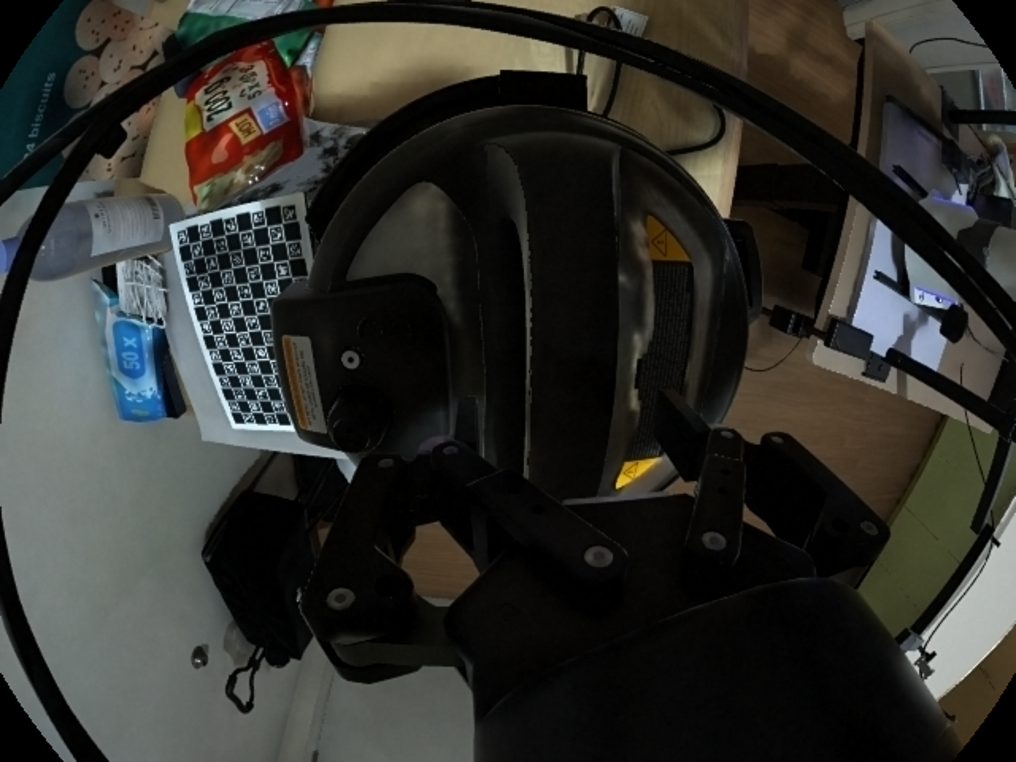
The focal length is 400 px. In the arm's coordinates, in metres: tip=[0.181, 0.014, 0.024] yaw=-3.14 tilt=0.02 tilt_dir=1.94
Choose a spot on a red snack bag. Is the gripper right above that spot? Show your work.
Red snack bag: at (265, 127)
Going straight down, the gripper lands at: (558, 388)
Error right in the picture ~ -0.262 m
Error up in the picture ~ 0.199 m
Picture right, in the arm's axes = (cos(yaw), sin(yaw)) = (cos(-3.14), sin(-3.14)) = (-1.000, -0.002)
Picture up, in the arm's axes = (-sin(yaw), cos(yaw)) = (0.002, -1.000)
Move = error right * picture right + error up * picture up = -0.262 * (-1.000, -0.002) + 0.199 * (0.002, -1.000) = (0.262, -0.198) m
Goal = tip + move = (0.181, 0.014) + (0.262, -0.198) = (0.443, -0.184) m
Distance to move = sqrt(0.262**2 + (-0.198)**2) = 0.328 m
Lined up (within 0.02 m)? 0.328 >= 0.02, so no
